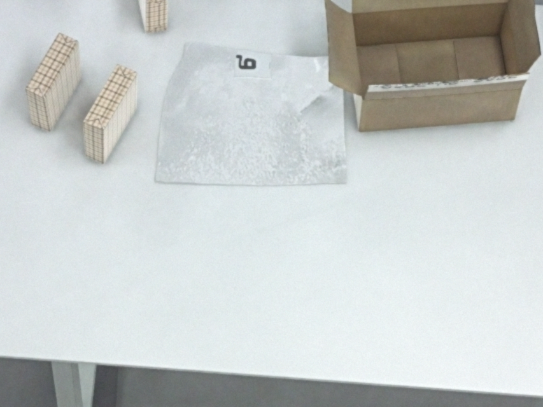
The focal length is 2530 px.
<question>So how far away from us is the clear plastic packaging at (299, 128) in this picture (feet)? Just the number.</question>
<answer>12</answer>
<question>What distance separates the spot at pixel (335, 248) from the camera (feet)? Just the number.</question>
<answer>11</answer>
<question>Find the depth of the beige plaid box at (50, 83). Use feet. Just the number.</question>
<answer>11</answer>
